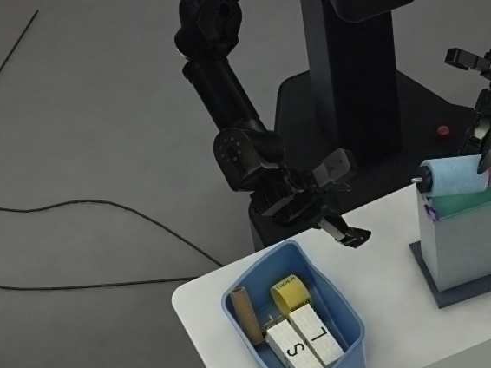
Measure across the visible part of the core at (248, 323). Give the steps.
Real span ≈ 11.4 cm
Edges: (236, 288), (256, 344)
Span in pixels = sqrt((256 - 236)^2 + (344 - 288)^2) = 59 px
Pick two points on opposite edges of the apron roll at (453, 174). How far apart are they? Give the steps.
Real span ≈ 6.8 cm
Edges: (452, 157), (456, 194)
Span in pixels = sqrt((456 - 452)^2 + (194 - 157)^2) = 37 px
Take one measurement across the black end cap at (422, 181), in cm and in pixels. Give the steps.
Real span ≈ 5.1 cm
Edges: (422, 165), (422, 193)
Span in pixels = 193 - 165 = 28 px
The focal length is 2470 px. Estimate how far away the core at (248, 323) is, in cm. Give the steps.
Depth = focal length * real span / span in pixels = 2470 * 11.4 / 59 = 477.3 cm
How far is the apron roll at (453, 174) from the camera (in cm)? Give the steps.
Depth = focal length * real span / span in pixels = 2470 * 6.8 / 37 = 453.9 cm
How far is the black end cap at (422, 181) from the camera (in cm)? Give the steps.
Depth = focal length * real span / span in pixels = 2470 * 5.1 / 28 = 449.9 cm
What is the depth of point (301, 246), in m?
4.86
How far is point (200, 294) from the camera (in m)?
4.82
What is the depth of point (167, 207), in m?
5.92
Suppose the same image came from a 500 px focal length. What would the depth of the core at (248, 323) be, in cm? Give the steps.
Depth = focal length * real span / span in pixels = 500 * 11.4 / 59 = 96.6 cm
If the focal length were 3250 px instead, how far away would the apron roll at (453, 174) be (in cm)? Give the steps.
Depth = focal length * real span / span in pixels = 3250 * 6.8 / 37 = 597.3 cm
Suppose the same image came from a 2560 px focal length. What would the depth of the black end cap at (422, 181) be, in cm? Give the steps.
Depth = focal length * real span / span in pixels = 2560 * 5.1 / 28 = 466.3 cm
